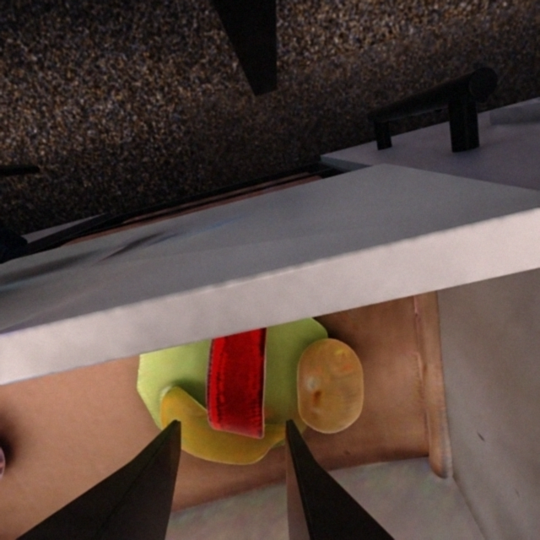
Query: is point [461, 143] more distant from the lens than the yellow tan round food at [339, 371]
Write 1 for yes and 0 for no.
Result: 1
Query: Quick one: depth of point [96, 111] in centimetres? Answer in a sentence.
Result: Point [96, 111] sits 54.8 cm from the camera.
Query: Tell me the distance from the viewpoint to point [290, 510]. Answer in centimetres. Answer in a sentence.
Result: The range from the camera to point [290, 510] is 10.6 cm.
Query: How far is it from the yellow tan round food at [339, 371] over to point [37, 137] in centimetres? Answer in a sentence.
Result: As the crow flies, the yellow tan round food at [339, 371] to point [37, 137] is 62.4 cm.
